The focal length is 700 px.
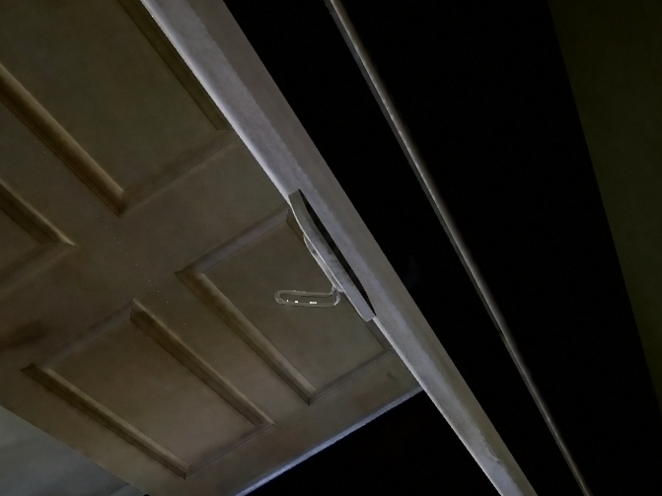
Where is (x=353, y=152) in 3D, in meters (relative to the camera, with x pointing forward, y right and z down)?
(0.346, 0.011, -0.047)

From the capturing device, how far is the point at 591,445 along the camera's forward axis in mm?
559

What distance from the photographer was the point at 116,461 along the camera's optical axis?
1768mm

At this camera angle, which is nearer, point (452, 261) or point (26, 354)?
point (452, 261)

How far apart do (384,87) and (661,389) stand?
33.9cm

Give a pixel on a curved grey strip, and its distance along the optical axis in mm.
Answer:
(335, 268), 204 mm

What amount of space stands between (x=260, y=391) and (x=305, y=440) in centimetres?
27.1

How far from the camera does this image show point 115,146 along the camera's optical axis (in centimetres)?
125.5

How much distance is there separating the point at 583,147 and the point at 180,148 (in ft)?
3.373

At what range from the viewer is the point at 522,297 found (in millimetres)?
420

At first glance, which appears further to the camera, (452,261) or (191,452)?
(191,452)

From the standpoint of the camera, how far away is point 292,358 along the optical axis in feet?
5.677

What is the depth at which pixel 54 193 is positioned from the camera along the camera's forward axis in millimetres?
1275

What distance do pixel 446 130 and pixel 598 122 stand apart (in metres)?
0.071

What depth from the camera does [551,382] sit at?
48.6 cm

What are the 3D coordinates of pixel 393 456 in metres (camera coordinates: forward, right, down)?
(1.931, 0.173, 0.579)

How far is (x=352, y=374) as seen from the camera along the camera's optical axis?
185.2 centimetres

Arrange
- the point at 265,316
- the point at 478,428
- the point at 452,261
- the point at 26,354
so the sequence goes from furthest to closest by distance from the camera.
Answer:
the point at 265,316, the point at 26,354, the point at 478,428, the point at 452,261
